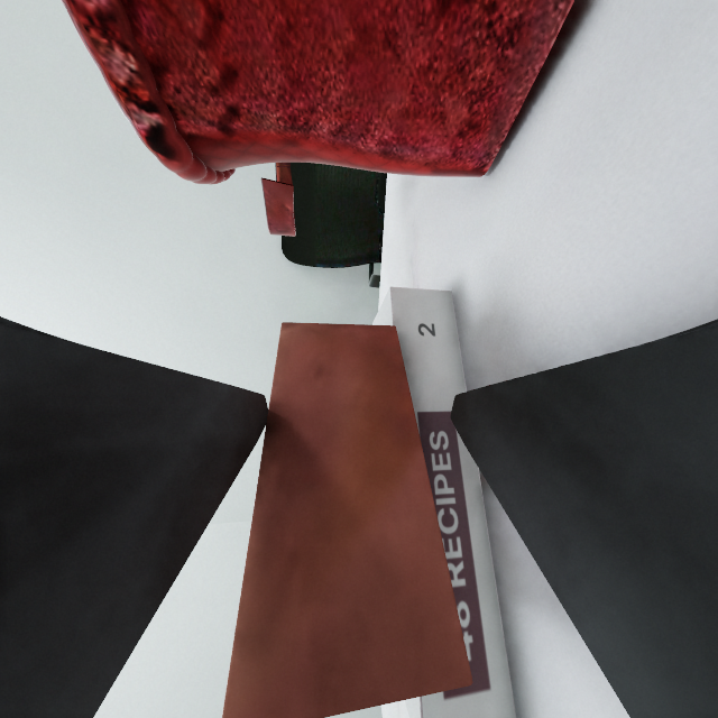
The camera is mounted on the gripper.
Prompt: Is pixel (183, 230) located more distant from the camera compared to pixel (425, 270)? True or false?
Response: True

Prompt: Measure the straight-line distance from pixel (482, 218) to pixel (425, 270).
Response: 7.2 cm

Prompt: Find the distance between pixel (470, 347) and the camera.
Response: 13.2 cm

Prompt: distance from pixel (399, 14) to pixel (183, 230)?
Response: 118.1 cm

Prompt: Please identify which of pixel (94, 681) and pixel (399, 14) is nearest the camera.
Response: Pixel (94, 681)

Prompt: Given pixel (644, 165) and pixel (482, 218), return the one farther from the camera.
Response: Pixel (482, 218)

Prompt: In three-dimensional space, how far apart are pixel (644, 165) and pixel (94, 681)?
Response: 15.5 cm

